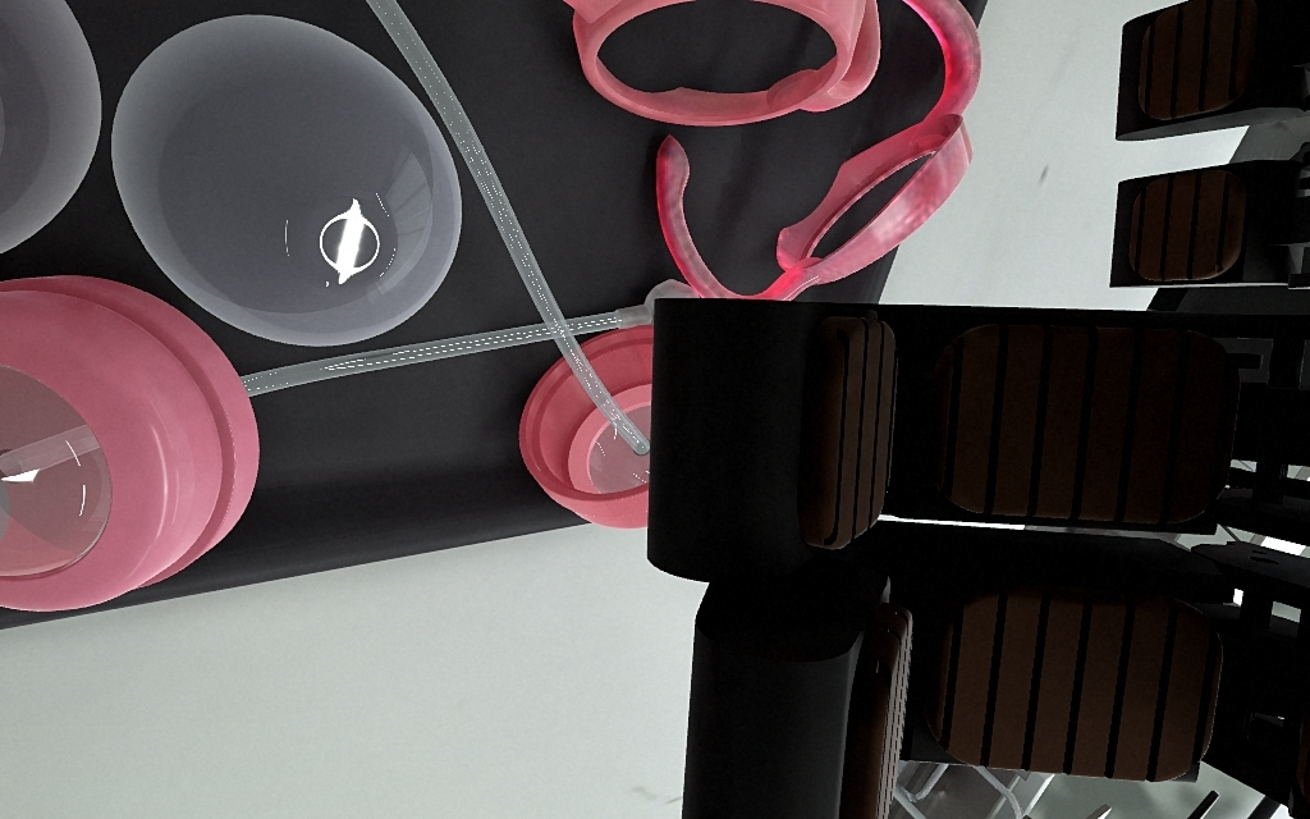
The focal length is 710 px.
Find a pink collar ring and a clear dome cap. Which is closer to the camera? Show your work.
Pink collar ring: at (583, 466), depth ~ 20.8 cm
Clear dome cap: at (243, 201), depth ~ 10.9 cm
Compare the depths: 10.9 < 20.8
Answer: clear dome cap
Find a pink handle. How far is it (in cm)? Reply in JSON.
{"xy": [672, 178], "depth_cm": 19.2}
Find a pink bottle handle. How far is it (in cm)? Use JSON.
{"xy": [838, 78], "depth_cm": 16.4}
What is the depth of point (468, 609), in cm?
24.1
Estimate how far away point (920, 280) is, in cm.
30.2
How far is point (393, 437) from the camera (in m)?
0.192
